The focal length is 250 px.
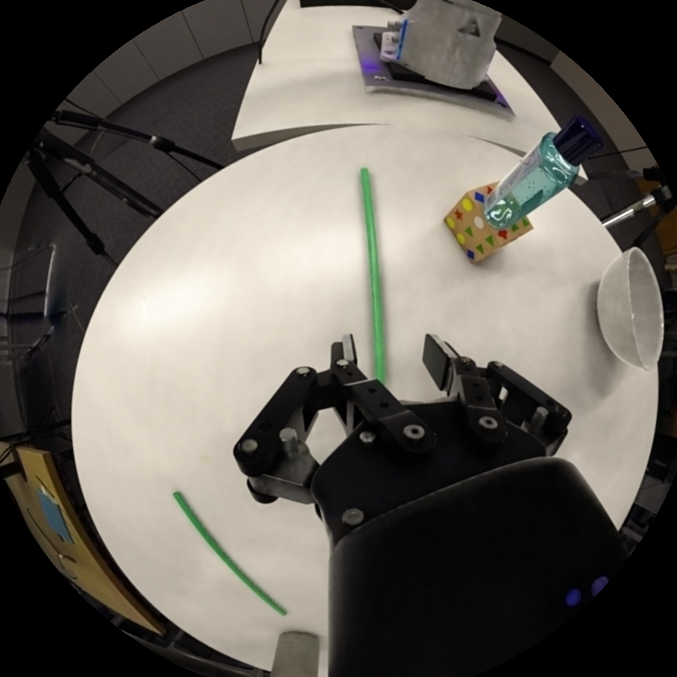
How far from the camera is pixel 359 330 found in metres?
0.213

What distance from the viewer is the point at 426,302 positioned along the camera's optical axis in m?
0.213

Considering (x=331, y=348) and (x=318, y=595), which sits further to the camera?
(x=318, y=595)

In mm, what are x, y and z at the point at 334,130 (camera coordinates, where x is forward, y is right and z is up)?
(220, -5, 241)

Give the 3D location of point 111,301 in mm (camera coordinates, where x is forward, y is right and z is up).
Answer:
(216, -277, 45)

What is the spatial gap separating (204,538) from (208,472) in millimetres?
99

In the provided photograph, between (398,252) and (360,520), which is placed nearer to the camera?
(360,520)

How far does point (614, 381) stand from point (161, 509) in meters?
0.658

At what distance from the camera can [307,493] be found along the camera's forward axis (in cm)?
6.6

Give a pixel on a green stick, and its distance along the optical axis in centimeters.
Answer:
(377, 311), 20.5 centimeters

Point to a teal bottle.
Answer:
(522, 196)

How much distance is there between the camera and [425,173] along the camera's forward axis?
21.8cm

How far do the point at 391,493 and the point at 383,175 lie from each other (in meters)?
0.265

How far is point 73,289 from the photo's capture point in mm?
967

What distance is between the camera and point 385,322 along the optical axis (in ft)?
0.699

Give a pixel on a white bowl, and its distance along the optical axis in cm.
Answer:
(621, 334), 14.9 cm

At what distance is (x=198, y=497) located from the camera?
0.683 ft

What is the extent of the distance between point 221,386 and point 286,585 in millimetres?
273

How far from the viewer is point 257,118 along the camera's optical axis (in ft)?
0.742

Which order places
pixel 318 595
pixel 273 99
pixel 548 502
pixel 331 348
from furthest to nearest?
pixel 273 99 → pixel 318 595 → pixel 331 348 → pixel 548 502
